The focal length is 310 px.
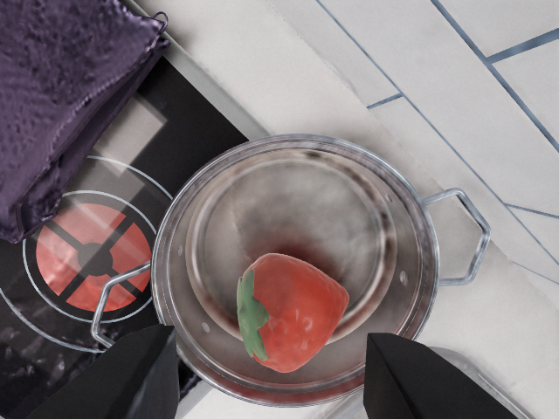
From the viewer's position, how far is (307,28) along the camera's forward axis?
113 millimetres

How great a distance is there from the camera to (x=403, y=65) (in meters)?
0.083

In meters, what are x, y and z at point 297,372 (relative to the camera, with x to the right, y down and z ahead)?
(0.007, 0.067, 0.126)

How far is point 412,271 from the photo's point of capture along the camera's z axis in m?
0.117

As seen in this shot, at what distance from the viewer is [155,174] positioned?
0.130 meters

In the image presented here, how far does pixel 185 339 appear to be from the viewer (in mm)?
114

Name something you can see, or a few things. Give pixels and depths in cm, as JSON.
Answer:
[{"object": "red toy", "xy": [299, 307], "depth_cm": 10.1}]

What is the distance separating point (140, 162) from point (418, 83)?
107 millimetres

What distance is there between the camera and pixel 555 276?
11.9 centimetres

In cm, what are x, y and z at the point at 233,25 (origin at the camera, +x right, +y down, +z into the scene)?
(-1.8, -7.3, 12.3)

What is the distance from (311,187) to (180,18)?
3.34 inches

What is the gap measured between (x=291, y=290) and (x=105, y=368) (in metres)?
0.057

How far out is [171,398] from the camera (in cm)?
7.4

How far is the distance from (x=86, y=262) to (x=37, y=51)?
0.274 feet

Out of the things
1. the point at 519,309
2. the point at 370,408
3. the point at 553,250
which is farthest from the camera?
the point at 519,309

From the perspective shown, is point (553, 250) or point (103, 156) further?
point (103, 156)

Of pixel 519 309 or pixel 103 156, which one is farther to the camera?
pixel 519 309

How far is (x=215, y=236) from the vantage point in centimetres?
13.4
